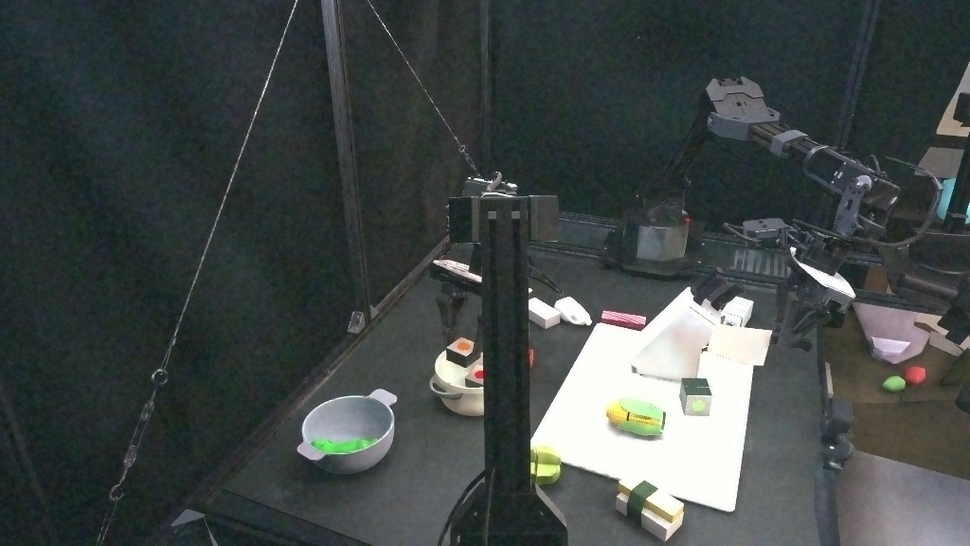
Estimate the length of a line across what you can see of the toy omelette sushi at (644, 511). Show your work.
True size ≈ 4.9 cm
Edge pixels: (637, 524), (659, 489)
Size in the image = √((659 - 637)² + (524 - 489)²) = 41 px
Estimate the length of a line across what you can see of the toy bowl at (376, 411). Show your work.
True size ≈ 12.2 cm
Edge pixels: (298, 445), (393, 425)
Size in the image = √((393 - 298)² + (445 - 425)²) = 97 px
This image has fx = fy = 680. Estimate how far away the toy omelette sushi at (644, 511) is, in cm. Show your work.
Distance from the camera = focal length · true size / size in the image = 680 · 4.9 / 41 = 81.3 cm
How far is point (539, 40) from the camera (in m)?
1.47
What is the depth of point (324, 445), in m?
0.90
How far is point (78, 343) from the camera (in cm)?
66.3
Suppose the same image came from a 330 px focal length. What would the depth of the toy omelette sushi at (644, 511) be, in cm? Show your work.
Distance from the camera = focal length · true size / size in the image = 330 · 4.9 / 41 = 39.4 cm
